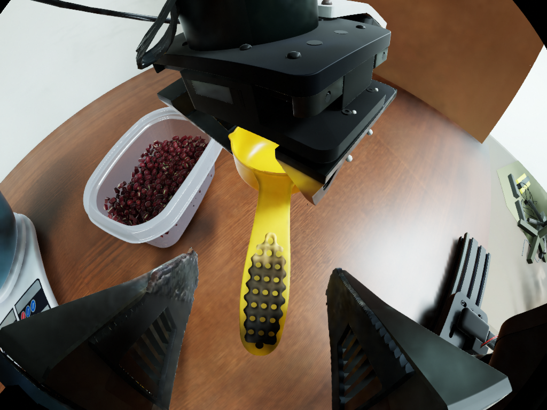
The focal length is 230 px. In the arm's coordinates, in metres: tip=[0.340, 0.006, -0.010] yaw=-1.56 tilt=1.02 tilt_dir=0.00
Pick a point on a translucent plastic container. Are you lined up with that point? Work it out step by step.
Translucent plastic container: pixel (115, 171)
Spot straight below the gripper: (263, 277)
Gap right in the image ≈ -0.170 m
Gap up in the image ≈ 0.104 m
Image right, in the arm's axes = (cos(yaw), sin(yaw)) = (cos(-1.56), sin(-1.56)) = (0.011, -1.000)
Image up, in the arm's axes = (-sin(yaw), cos(yaw)) = (1.000, 0.011)
Move = gap right × image right + gap up × image up = -0.170 × (0.011, -1.000) + 0.104 × (1.000, 0.011) = (0.102, 0.171) m
Target = tip + move = (0.340, 0.006) + (0.102, 0.171) = (0.442, 0.177) m
Distance to move = √(0.102² + 0.171²) = 0.199 m
Lined up (within 0.02 m)? 0.199 ≥ 0.02, so no
